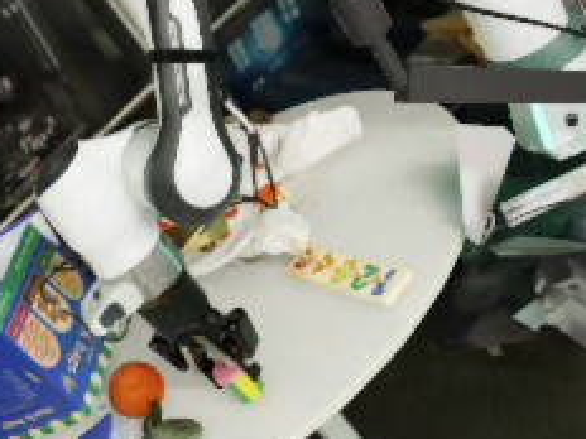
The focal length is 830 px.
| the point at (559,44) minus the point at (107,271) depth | 6 inches |
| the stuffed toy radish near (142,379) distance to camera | 43 inches |
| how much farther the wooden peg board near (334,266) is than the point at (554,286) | 7 inches |
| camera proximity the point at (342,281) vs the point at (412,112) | the point at (342,281) |
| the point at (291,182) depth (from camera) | 55 inches |
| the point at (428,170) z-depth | 48 inches |
